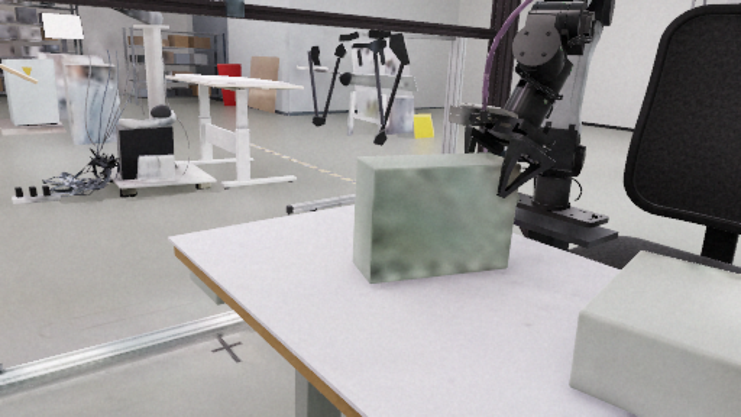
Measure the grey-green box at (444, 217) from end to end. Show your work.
Real size ≈ 22.2 cm
Edges: (354, 220), (514, 215)
Size in the image = √((514 - 354)² + (220 - 215)²) = 160 px
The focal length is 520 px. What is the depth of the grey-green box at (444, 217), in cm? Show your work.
Depth = focal length × real size / size in the image = 520 × 22.2 / 160 = 72.2 cm
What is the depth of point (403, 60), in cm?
235.6
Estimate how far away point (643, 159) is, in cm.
135.4
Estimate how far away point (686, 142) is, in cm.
129.5
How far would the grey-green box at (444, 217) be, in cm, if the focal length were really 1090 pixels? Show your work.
Depth = focal length × real size / size in the image = 1090 × 22.2 / 160 = 151.2 cm
